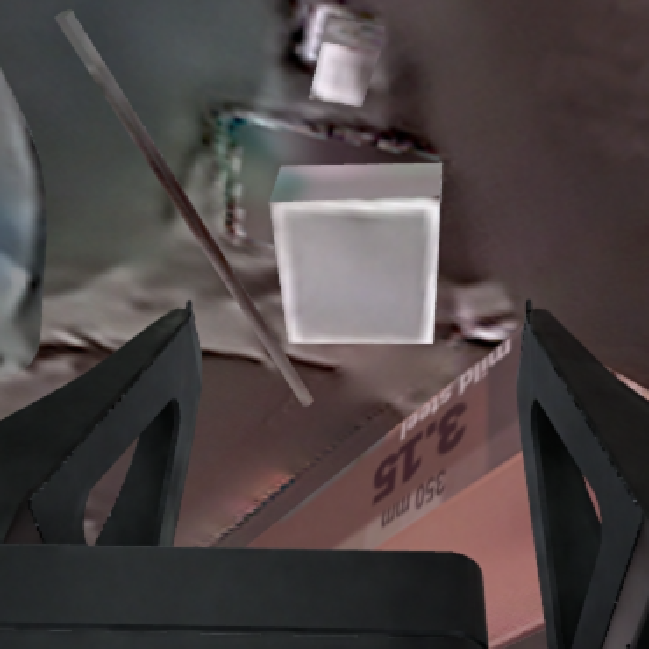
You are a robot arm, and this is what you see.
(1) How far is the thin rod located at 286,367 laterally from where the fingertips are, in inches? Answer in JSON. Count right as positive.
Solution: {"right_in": -0.8}
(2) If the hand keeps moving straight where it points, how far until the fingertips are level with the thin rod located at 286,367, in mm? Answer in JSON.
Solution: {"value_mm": 45}
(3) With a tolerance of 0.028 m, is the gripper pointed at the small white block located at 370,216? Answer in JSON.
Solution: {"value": true}
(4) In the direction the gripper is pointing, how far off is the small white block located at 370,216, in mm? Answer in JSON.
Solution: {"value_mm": 25}
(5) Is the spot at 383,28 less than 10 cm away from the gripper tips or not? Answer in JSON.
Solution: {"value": true}
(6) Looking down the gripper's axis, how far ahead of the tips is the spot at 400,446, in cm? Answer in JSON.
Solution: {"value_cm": 3.8}
